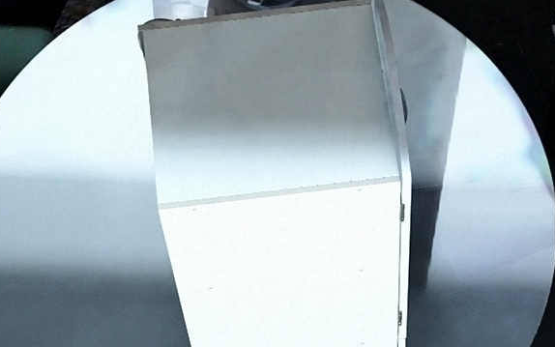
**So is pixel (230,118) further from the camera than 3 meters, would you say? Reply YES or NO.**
NO

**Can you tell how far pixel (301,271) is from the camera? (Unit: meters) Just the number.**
2.23

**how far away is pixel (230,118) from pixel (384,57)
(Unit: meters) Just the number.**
0.20

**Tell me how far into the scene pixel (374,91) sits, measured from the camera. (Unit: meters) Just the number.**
2.10

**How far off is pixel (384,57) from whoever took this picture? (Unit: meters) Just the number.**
2.11

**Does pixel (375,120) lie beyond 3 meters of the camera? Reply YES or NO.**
NO

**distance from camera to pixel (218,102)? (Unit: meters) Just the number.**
2.11

